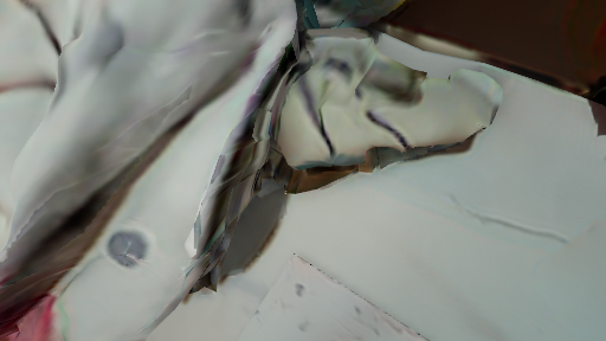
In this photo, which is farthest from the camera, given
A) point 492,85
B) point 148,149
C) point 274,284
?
point 274,284

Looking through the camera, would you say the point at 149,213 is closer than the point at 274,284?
Yes

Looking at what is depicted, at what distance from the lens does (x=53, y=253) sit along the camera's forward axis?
3.37 inches

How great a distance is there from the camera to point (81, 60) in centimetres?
7.1

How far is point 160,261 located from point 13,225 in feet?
0.140

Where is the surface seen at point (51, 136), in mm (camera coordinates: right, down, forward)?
(-59, -8, 69)

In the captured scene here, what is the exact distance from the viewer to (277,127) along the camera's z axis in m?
0.138

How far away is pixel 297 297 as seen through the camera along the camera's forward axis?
21.1 cm

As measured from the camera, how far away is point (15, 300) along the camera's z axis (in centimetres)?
8.6

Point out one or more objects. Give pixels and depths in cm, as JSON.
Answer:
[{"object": "crumpled cloth", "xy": [359, 108], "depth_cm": 13.3}]

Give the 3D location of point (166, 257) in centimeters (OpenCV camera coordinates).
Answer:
(-4.8, 3.0, 10.2)

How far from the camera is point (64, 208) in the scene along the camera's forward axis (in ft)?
0.264

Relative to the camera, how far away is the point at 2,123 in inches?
3.27

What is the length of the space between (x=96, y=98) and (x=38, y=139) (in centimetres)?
1.6

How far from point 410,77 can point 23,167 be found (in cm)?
14.5

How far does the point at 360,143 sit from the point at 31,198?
10.8 centimetres

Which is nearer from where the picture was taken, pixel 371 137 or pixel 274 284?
pixel 371 137

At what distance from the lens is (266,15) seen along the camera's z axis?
9.9cm
